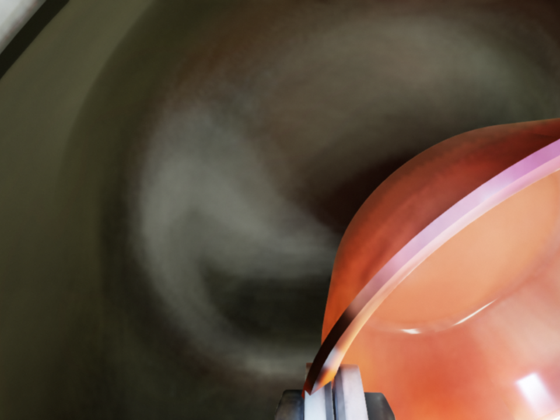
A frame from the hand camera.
[INFO] distance from camera to point column 129, row 136: 0.121 m
[INFO] distance from camera to point column 444, row 112: 0.145 m
[INFO] distance from camera to point column 403, row 7: 0.120 m
[INFO] distance from camera to point column 255, row 251: 0.168 m
[INFO] distance from camera to point column 541, row 254: 0.155 m
[INFO] distance from camera to point column 45, row 149: 0.071 m
[INFO] viewer distance to point column 250, row 266: 0.173 m
